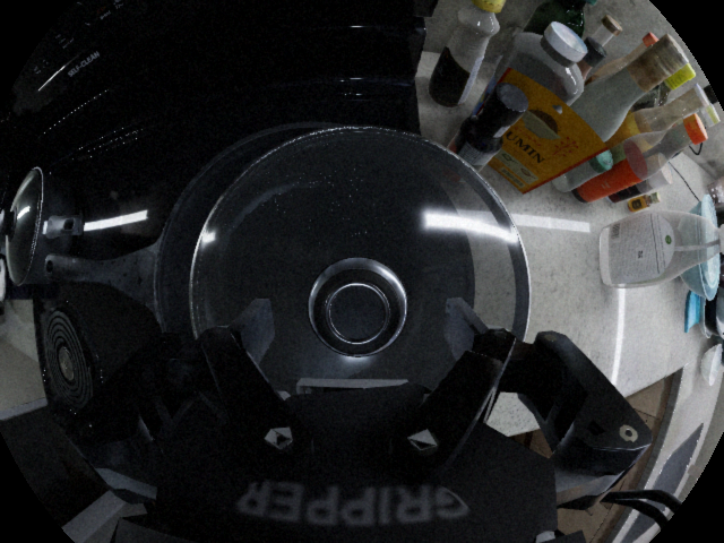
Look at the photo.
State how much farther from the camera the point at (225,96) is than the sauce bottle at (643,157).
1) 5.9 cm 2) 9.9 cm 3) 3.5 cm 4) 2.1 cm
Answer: 2
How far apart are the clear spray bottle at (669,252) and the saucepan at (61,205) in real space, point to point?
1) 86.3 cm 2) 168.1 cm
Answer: 1
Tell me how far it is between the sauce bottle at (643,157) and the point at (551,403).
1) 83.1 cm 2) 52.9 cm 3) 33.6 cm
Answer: 3
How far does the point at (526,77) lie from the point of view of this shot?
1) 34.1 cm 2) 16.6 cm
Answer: 2
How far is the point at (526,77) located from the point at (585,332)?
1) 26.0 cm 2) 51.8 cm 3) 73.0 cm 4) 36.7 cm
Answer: 4
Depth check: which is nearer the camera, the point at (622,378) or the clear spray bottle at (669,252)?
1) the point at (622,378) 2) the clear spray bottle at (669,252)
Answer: 2
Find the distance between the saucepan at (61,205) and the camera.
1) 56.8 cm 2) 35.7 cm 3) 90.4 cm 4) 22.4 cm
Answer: 4
